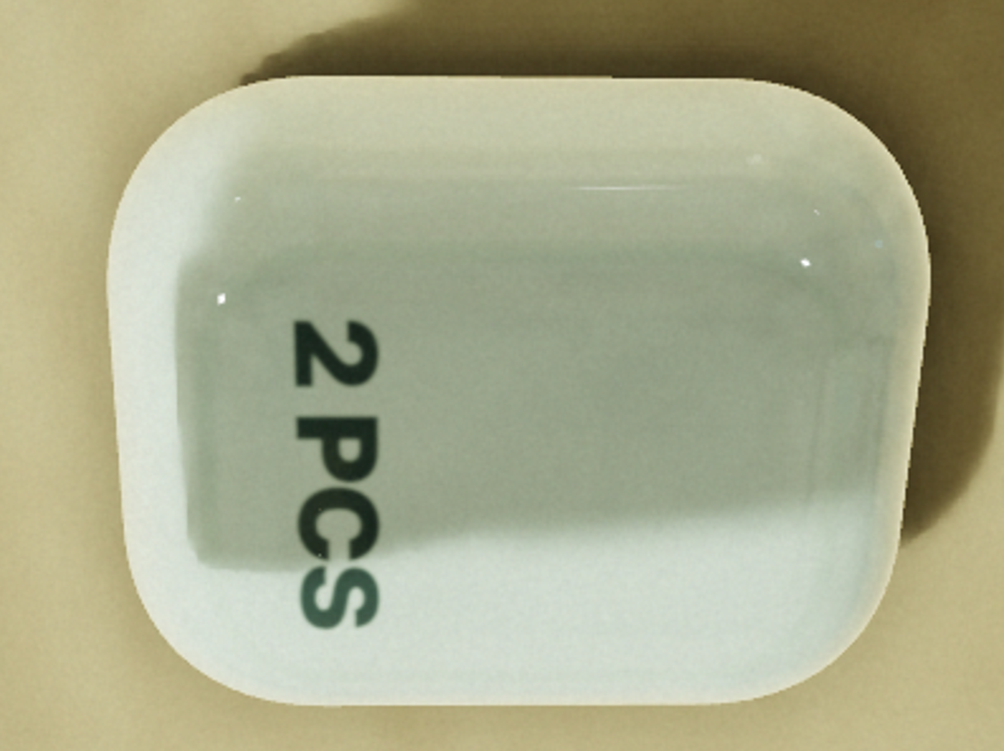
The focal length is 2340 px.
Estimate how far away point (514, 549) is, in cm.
15.1
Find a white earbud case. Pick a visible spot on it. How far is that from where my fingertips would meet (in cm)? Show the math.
Where the fingertips would meet: at (647, 602), depth: about 13.4 cm
White earbud case: at (395, 398), depth: about 14.5 cm
Forward = object depth - fingertip depth = 14.5 - 13.4 = 1.1 cm
Right of the fingertips: about -1.5 cm
Down from the fingertips: about -1.2 cm
Straight-line distance = sqrt(forward^2 + right^2 + down^2) = sqrt(1.1^2 + (-1.5)^2 + (-1.2)^2) = 2.2 cm
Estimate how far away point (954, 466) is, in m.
0.17
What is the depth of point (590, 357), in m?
0.14
